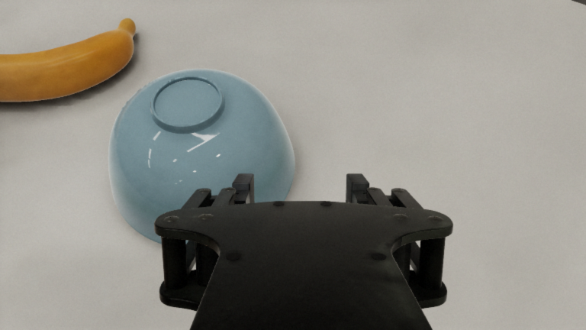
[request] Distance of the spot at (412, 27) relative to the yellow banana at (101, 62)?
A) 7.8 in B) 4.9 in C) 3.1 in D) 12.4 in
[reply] D) 12.4 in
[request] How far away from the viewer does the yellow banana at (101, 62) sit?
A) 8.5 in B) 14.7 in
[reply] B) 14.7 in
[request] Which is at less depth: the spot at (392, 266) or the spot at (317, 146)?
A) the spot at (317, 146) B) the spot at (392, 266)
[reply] B) the spot at (392, 266)
